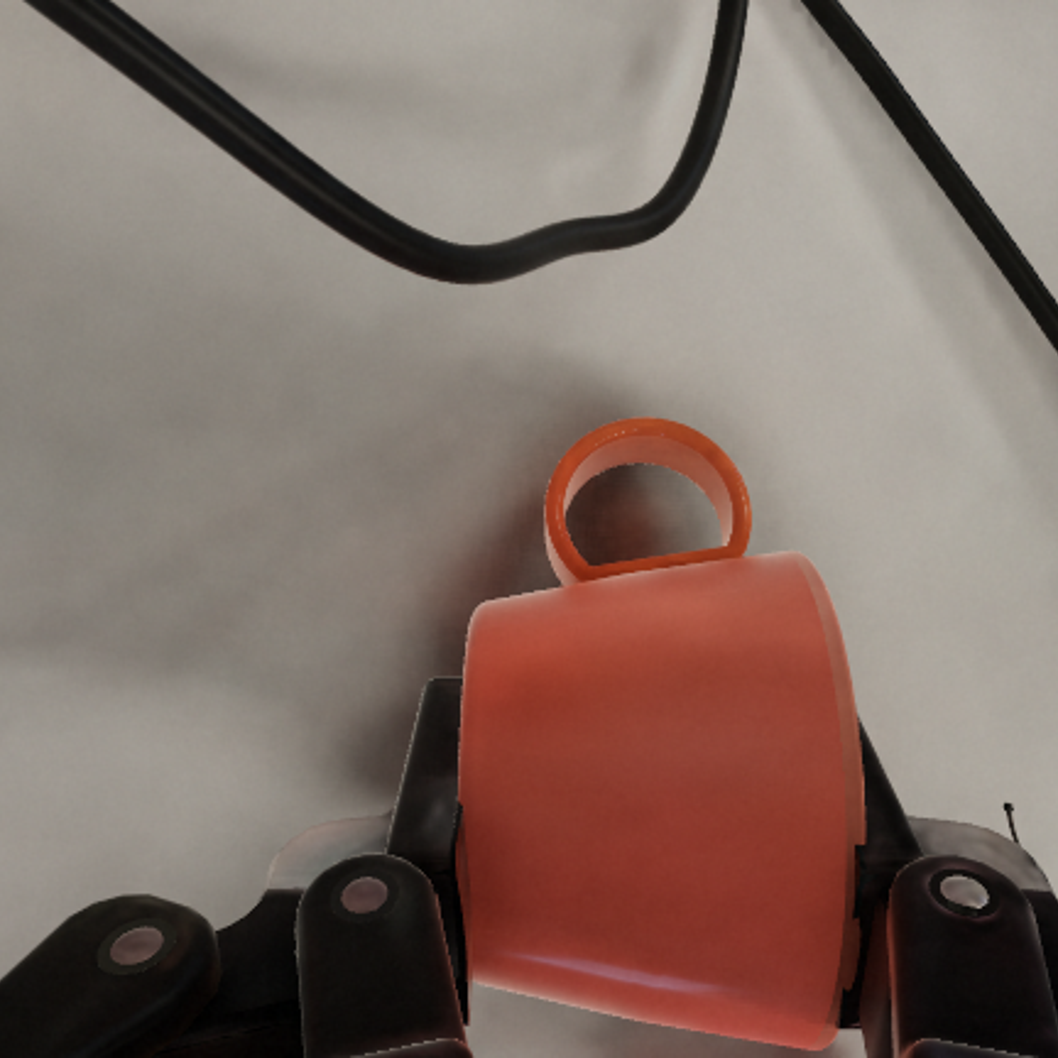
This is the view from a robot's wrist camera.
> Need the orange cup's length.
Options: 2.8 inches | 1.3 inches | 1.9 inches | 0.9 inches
2.8 inches
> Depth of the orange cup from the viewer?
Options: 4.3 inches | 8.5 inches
4.3 inches
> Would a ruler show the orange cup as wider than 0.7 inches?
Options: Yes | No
Yes
